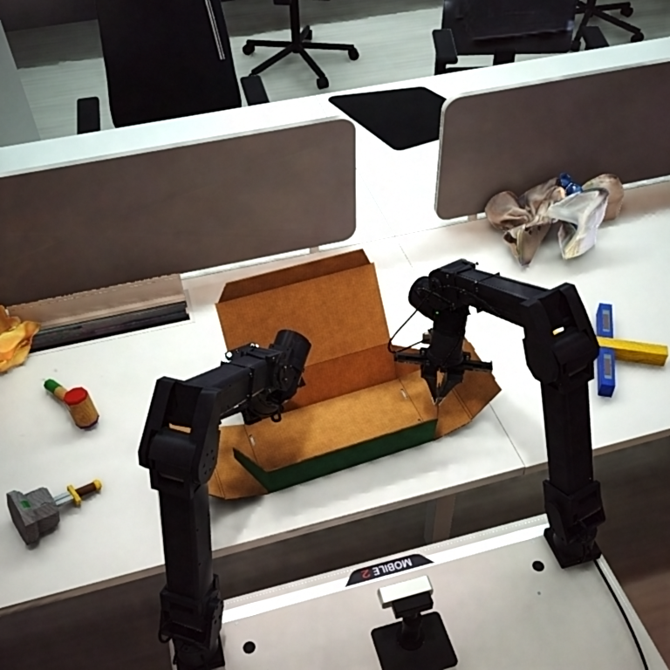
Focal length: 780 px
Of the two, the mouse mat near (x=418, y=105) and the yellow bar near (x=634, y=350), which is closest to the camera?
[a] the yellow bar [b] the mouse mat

[a]

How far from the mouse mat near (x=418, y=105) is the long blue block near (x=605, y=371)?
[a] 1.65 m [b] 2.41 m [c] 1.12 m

[c]

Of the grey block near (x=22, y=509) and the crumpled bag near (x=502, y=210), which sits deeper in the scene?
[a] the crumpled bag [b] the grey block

[a]

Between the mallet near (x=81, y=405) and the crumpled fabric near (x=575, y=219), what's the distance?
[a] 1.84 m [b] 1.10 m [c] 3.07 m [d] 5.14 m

[b]

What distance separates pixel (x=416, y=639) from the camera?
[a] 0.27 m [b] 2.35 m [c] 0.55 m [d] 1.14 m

[d]

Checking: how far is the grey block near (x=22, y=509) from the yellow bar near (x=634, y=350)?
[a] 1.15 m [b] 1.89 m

[a]

